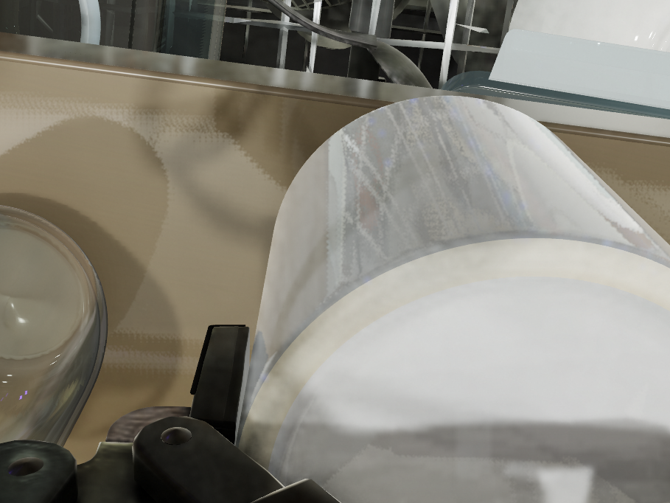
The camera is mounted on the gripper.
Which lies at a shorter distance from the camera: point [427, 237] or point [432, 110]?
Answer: point [427, 237]
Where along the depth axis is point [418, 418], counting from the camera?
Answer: roughly 4.8 in
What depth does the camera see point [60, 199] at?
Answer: roughly 10.3 in
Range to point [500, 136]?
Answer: roughly 6.5 in
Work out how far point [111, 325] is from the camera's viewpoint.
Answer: roughly 10.9 in
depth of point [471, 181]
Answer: roughly 5.4 in
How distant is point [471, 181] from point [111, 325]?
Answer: roughly 6.7 in
